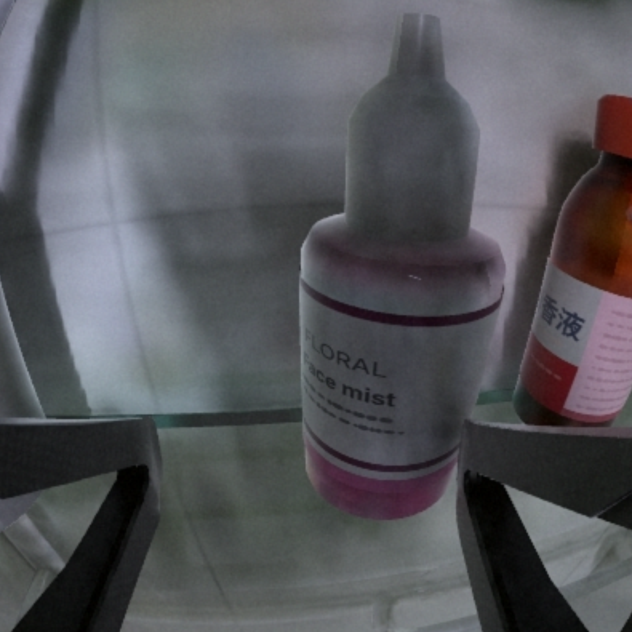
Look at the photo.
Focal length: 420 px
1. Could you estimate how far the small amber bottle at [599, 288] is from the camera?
9.0 centimeters.
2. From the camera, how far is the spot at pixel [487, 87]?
10.5 centimeters.
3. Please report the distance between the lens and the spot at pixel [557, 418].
10.9 centimeters.
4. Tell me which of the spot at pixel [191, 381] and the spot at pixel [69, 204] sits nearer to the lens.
The spot at pixel [69, 204].
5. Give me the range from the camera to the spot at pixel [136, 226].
11.4 centimeters.
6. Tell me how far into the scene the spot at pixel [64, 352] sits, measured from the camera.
13.0 centimeters.
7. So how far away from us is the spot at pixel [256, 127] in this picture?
10.6 centimeters.
